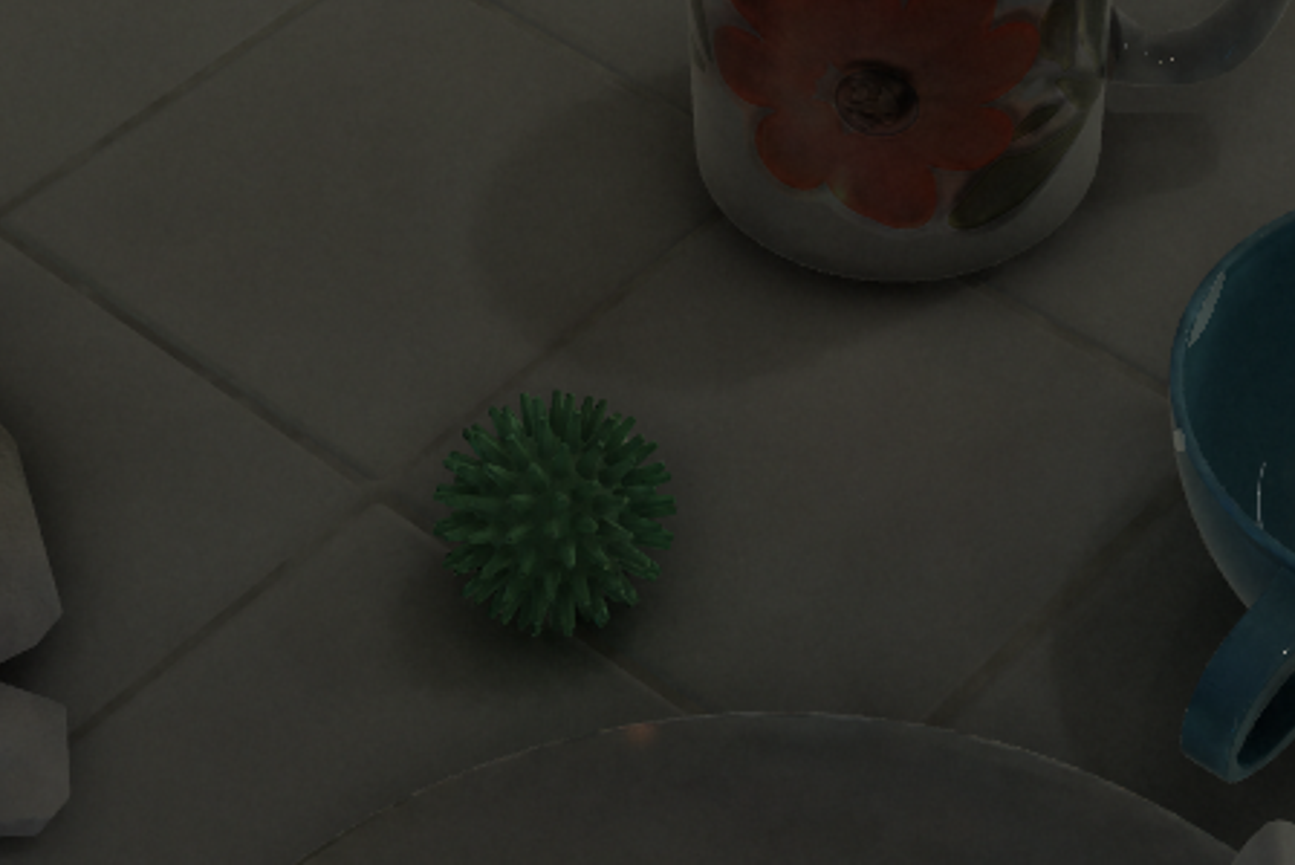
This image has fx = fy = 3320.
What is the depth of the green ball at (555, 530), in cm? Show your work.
Real span ≈ 4.2 cm
Edge pixels: (555, 390), (555, 630)
Apparent span = 630 - 390 = 240 px
Depth = focal length * real span / apparent span = 3320 * 4.2 / 240 = 58.1 cm
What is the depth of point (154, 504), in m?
0.606
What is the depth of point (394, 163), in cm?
67.2
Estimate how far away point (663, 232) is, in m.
0.654
